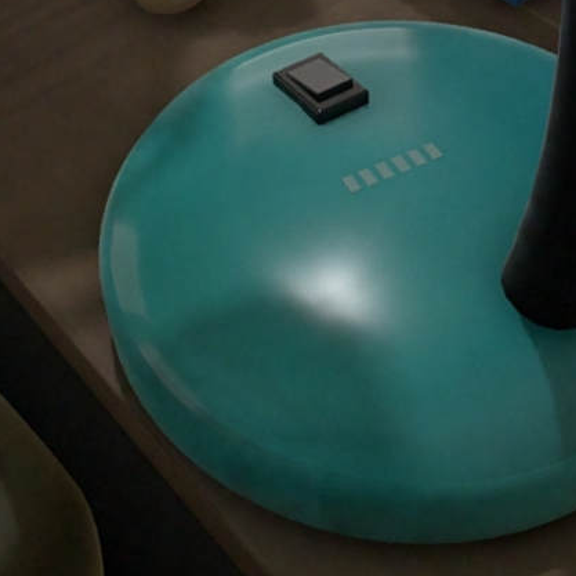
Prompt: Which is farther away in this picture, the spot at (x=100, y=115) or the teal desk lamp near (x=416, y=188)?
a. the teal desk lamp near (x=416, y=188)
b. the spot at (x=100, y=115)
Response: b. the spot at (x=100, y=115)

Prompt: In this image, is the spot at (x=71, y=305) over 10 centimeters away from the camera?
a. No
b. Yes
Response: b. Yes

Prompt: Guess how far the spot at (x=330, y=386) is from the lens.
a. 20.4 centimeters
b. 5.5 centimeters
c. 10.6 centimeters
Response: a. 20.4 centimeters

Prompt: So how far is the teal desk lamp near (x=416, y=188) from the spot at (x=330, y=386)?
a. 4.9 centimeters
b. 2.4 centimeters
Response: a. 4.9 centimeters

